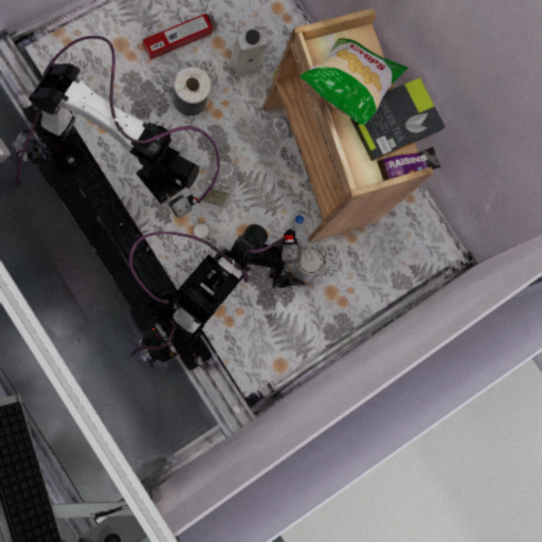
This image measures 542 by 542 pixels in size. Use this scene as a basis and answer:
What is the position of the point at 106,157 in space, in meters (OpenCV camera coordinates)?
(-0.434, -0.300, 2.272)

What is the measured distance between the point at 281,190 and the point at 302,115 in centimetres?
25.3

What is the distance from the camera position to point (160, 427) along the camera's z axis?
217.8cm

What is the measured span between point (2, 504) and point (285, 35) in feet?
4.743

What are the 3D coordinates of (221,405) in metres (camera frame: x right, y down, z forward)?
(-0.126, 0.346, 2.209)

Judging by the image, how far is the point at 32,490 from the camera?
1.727 m

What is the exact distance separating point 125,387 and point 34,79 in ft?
2.795

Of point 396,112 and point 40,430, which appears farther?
point 40,430

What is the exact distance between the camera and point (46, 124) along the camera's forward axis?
6.796 ft

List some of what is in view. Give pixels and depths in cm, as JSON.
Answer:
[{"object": "wooden shelf", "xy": [364, 202], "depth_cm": 197.1}, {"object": "white container", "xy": [242, 55], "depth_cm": 224.9}, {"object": "roll", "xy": [188, 88], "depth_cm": 230.7}, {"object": "red box", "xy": [162, 47], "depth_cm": 230.6}]

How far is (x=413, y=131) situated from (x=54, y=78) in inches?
31.27

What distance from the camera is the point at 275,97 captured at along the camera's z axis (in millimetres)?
2277

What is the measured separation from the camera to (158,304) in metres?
2.204

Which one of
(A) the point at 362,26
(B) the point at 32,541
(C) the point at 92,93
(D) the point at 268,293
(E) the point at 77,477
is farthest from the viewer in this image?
(D) the point at 268,293

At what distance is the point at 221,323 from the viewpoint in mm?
2242

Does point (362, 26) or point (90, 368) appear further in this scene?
point (90, 368)

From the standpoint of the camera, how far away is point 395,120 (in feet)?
6.299

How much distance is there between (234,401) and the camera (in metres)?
2.216
